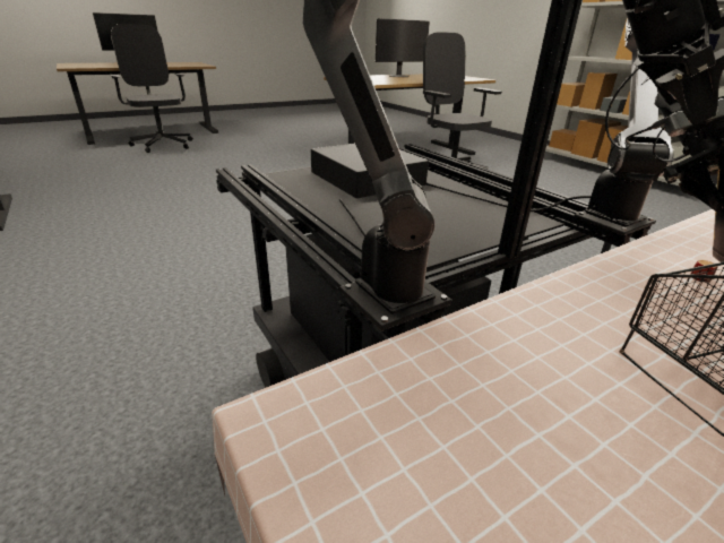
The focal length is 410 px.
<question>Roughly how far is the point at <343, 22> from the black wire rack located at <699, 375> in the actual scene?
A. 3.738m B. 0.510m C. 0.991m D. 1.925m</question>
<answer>B</answer>
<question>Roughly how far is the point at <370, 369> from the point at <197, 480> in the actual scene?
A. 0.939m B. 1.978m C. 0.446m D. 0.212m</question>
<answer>A</answer>
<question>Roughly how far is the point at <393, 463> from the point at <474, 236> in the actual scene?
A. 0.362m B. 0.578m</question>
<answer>B</answer>
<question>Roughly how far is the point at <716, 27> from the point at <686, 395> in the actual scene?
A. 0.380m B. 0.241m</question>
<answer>A</answer>
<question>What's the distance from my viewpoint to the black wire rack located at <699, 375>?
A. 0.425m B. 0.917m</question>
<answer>A</answer>
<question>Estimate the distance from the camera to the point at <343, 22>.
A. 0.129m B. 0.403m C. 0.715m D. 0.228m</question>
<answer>B</answer>
